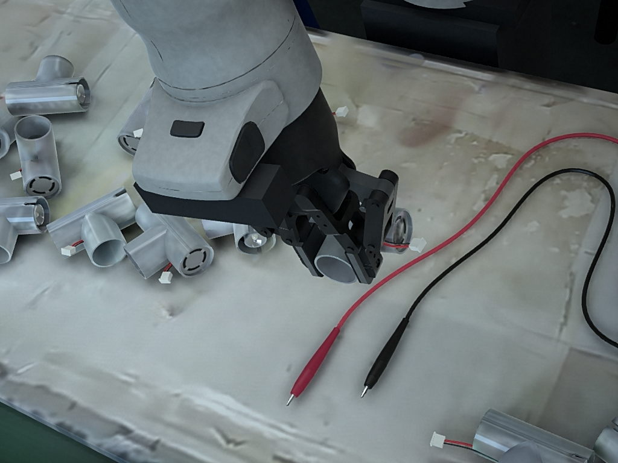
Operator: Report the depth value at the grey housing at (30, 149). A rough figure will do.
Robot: 94 cm.
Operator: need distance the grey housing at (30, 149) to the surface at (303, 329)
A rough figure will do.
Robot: 30 cm.
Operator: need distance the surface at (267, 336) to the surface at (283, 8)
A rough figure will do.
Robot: 32 cm.
